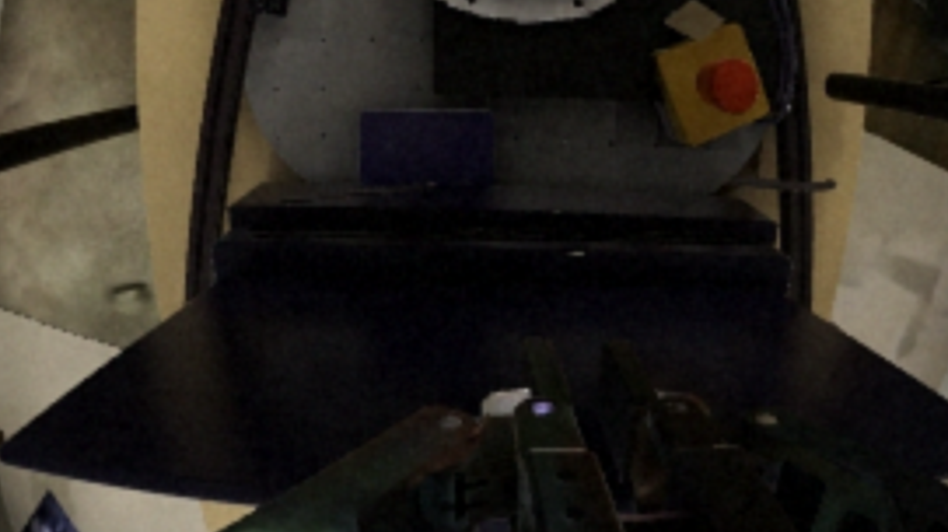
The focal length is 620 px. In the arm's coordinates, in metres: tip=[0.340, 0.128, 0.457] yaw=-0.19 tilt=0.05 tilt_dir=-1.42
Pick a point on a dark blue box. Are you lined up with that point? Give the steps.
Dark blue box: pixel (442, 159)
Going straight down, the gripper lands at: (503, 162)
Offset right in the image ≈ -0.049 m
Offset up in the image ≈ 0.007 m
Image right, in the arm's axes = (cos(yaw), sin(yaw)) = (cos(-0.19), sin(-0.19)) = (0.982, -0.189)
Image up, in the arm's axes = (-sin(yaw), cos(yaw)) = (0.189, 0.982)
Move = offset right × image right + offset up × image up = -0.049 × (0.982, -0.189) + 0.007 × (0.189, 0.982) = (-0.047, 0.016) m
Target = tip + move = (0.340, 0.128) + (-0.047, 0.016) = (0.293, 0.144) m
Distance to move = √((-0.047)² + 0.016²) = 0.050 m
Lined up (within 0.02 m)? 0.050 ≥ 0.02, so no
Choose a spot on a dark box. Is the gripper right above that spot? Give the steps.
Dark box: pixel (617, 215)
Going straight down, the gripper lands at: (503, 162)
Offset right in the image ≈ 0.080 m
Offset up in the image ≈ -0.022 m
Image right, in the arm's axes = (cos(yaw), sin(yaw)) = (cos(-0.19), sin(-0.19)) = (0.982, -0.189)
Image up, in the arm's axes = (-sin(yaw), cos(yaw)) = (0.189, 0.982)
Move = offset right × image right + offset up × image up = 0.080 × (0.982, -0.189) + (-0.022) × (0.189, 0.982) = (0.074, -0.037) m
Target = tip + move = (0.340, 0.128) + (0.074, -0.037) = (0.414, 0.091) m
Distance to move = √(0.074² + (-0.037)²) = 0.083 m
Lined up (within 0.02 m)? 0.083 ≥ 0.02, so no
